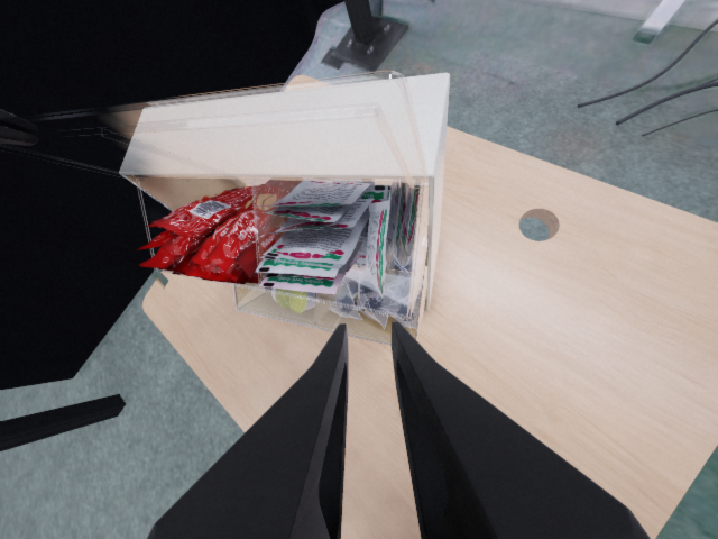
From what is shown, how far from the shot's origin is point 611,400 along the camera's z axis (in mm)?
282

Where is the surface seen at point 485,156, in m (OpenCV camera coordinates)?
(0.193, -0.173, 0.378)

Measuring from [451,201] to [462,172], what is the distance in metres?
0.050

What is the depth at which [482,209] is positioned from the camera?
36.4cm

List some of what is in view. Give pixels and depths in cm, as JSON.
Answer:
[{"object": "red sachet", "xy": [211, 212], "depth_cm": 23.2}]

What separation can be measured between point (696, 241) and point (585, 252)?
0.352ft

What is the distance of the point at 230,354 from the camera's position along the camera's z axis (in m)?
0.438

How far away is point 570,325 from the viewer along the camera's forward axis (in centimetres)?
30.7

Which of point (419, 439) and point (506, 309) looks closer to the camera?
point (419, 439)

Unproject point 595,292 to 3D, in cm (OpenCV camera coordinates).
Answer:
(29.3, 2.9, 30.6)

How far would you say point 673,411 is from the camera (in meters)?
0.266

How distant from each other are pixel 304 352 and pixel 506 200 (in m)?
0.383

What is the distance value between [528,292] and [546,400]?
5.15 inches

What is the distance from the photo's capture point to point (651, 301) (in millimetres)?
289

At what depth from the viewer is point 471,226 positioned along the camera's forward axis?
36.3cm

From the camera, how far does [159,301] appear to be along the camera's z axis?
0.512 meters

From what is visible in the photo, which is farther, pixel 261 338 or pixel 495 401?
pixel 261 338

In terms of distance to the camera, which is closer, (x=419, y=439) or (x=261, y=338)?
(x=419, y=439)
